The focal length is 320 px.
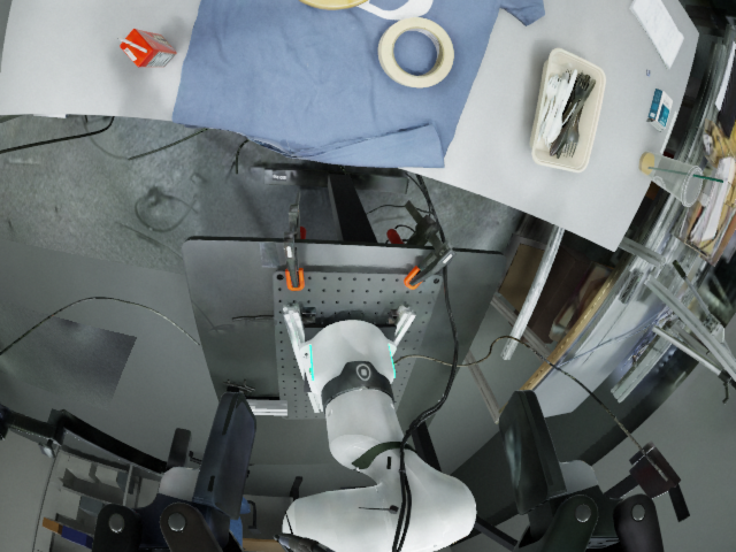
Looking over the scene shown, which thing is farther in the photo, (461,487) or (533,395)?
(461,487)

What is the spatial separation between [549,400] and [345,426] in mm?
1221

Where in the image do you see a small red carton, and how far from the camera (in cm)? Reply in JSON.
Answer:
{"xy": [155, 56], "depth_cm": 29.6}

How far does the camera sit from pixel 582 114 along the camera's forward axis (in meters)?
0.48

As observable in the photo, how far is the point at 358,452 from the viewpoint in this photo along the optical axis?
39.3cm

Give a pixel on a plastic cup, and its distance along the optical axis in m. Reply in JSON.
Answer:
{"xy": [667, 169], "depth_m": 0.489}

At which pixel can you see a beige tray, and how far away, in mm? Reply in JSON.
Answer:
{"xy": [589, 117], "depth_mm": 471}

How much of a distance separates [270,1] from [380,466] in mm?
667

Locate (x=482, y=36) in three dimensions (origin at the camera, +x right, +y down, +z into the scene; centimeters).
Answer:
(18.6, -39.0, 40.0)

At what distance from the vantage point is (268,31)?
1.170ft

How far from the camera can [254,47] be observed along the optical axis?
14.43 inches

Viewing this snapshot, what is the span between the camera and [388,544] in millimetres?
282

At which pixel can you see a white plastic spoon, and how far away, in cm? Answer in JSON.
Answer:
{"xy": [551, 137], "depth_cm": 49.9}

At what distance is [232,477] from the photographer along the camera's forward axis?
0.07 metres

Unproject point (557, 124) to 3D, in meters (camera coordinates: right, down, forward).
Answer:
(0.351, -0.280, 0.481)

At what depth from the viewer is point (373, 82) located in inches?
16.86

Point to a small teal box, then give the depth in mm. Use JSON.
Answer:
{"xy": [656, 112], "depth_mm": 486}

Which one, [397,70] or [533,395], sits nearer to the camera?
[533,395]

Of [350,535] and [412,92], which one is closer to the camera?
[350,535]

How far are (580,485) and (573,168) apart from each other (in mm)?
627

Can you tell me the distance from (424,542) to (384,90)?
622 millimetres

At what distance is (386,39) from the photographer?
14.69 inches
